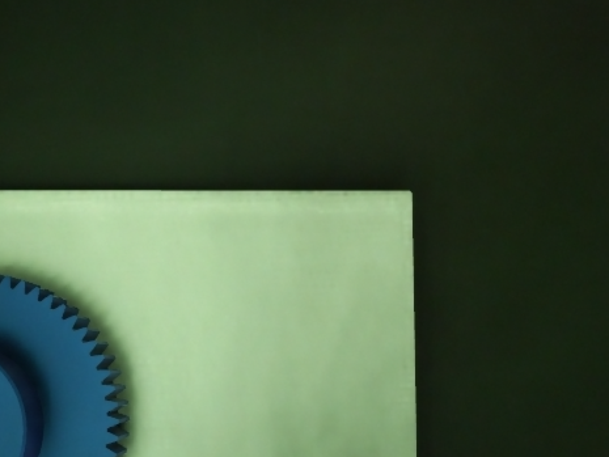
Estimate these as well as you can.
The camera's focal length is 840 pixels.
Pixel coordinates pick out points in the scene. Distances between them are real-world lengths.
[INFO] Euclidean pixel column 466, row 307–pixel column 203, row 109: 7.3 cm.
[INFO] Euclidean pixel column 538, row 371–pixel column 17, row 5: 14.3 cm.
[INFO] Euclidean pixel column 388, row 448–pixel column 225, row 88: 8.6 cm.
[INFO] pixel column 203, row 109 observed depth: 18.9 cm.
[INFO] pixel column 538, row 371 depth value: 17.9 cm.
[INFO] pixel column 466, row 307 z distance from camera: 18.2 cm.
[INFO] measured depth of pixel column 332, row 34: 19.1 cm.
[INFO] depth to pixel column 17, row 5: 19.3 cm.
